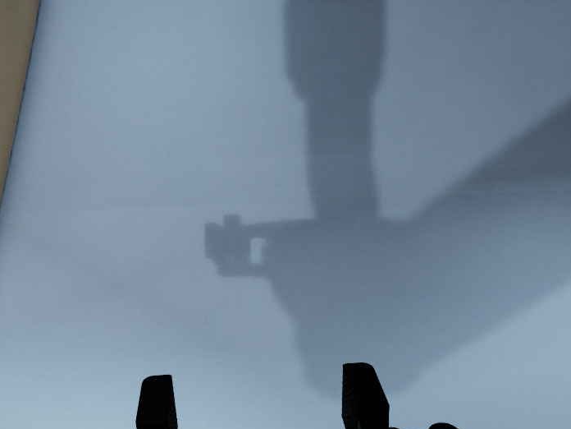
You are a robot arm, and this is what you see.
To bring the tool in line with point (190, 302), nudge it left.
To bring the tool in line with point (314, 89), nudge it right.
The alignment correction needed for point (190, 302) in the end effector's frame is 1 inch to the left and 3 inches down.
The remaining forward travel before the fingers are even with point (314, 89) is 8 inches.
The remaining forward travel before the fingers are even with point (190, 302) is 8 inches.
